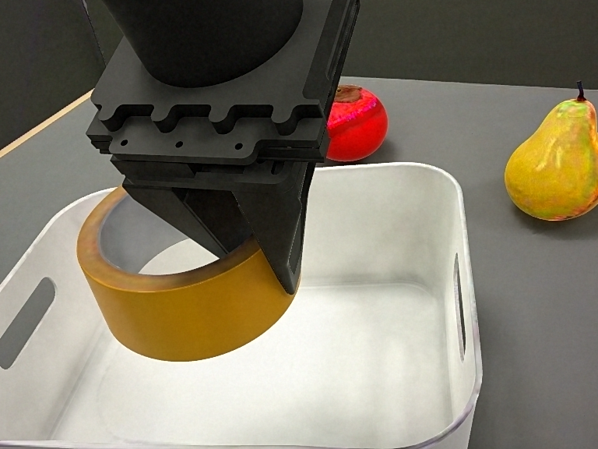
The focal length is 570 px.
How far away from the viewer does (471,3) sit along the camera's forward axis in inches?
49.14

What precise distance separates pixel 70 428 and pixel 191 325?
20.9 cm

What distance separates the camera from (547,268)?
408 millimetres

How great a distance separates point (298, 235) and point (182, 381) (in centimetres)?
19.6

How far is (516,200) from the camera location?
0.441 metres

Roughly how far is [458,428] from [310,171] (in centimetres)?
11.8

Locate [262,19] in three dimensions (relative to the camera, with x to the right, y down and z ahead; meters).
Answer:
(-0.010, -0.058, 0.163)

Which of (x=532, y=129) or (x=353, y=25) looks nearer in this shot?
(x=353, y=25)

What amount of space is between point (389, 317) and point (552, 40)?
3.463ft

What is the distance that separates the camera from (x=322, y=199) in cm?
40.1

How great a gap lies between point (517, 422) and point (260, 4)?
0.890ft

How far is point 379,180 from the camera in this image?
0.386 meters

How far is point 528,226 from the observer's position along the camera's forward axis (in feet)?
1.465

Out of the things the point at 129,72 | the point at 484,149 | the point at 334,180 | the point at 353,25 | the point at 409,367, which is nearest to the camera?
the point at 129,72

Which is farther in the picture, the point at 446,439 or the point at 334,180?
the point at 334,180

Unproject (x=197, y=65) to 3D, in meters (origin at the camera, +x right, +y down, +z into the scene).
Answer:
(-0.030, -0.046, 0.167)

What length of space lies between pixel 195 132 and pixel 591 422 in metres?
0.274

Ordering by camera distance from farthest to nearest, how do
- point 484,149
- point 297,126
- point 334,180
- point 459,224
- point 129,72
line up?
point 484,149 > point 334,180 > point 459,224 > point 129,72 > point 297,126

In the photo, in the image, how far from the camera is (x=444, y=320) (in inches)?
15.01

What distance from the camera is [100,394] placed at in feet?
1.281

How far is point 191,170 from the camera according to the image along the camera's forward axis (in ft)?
0.583

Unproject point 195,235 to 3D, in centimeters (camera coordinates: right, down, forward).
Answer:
(-3.9, 0.4, 21.5)

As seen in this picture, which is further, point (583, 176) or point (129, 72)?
point (583, 176)
